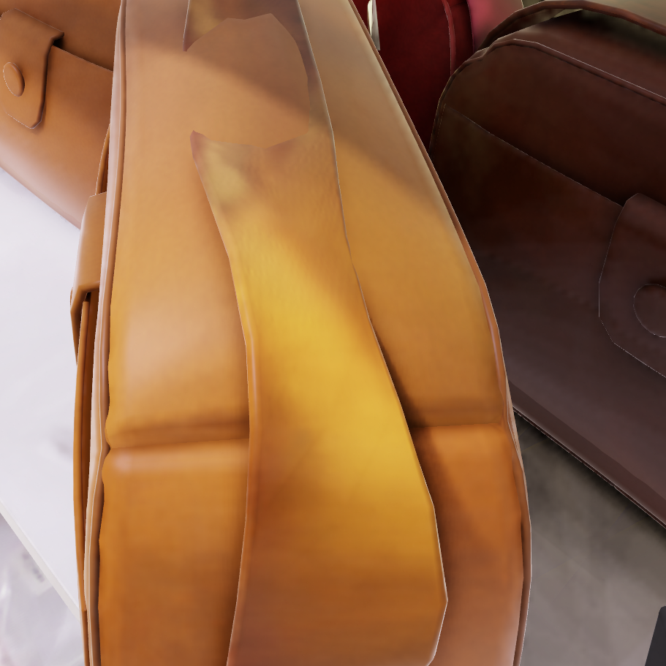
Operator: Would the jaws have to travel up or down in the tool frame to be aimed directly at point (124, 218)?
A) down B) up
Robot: B
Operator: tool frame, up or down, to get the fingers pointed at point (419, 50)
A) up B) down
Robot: A
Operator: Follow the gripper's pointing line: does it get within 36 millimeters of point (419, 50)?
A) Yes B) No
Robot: B
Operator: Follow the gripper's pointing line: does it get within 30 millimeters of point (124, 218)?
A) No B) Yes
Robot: A
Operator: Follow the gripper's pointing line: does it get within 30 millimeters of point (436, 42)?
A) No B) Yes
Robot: A
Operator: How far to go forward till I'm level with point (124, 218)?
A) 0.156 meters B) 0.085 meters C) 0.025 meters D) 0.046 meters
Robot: B
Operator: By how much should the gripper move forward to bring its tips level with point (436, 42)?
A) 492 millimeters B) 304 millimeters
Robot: B
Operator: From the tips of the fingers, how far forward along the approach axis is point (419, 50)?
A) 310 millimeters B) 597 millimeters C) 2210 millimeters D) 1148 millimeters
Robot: A
